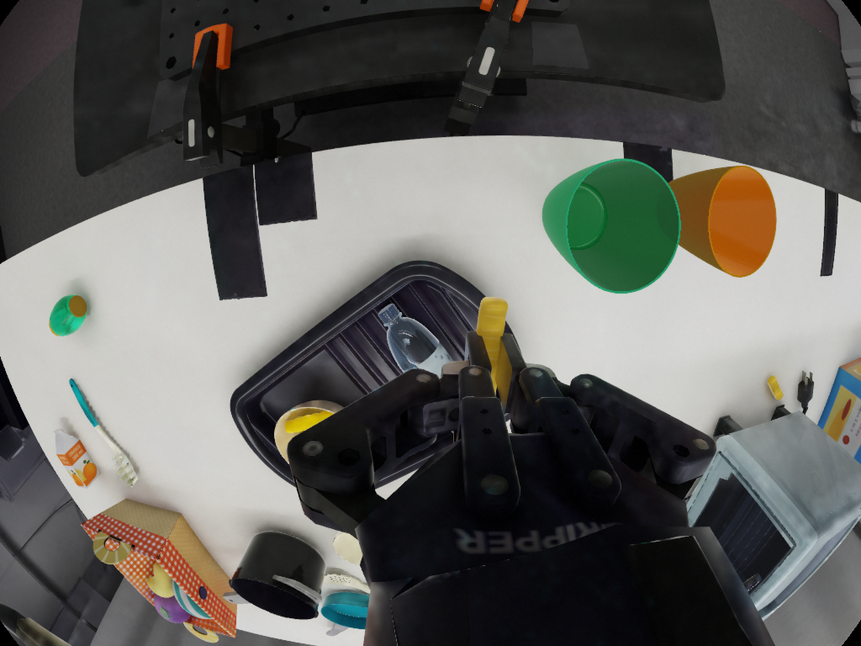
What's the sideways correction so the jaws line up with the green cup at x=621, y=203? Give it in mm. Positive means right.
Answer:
109
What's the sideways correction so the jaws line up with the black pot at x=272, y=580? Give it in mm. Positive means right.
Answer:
-206
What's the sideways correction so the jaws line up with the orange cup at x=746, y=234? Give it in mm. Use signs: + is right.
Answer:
218
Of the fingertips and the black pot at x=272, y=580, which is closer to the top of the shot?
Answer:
the fingertips
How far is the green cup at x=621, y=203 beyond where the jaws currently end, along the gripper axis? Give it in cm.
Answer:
8.8
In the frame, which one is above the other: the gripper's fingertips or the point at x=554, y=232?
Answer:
the point at x=554, y=232
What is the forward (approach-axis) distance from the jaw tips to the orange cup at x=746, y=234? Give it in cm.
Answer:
6.0
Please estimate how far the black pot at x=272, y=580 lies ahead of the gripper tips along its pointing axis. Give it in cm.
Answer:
1.5
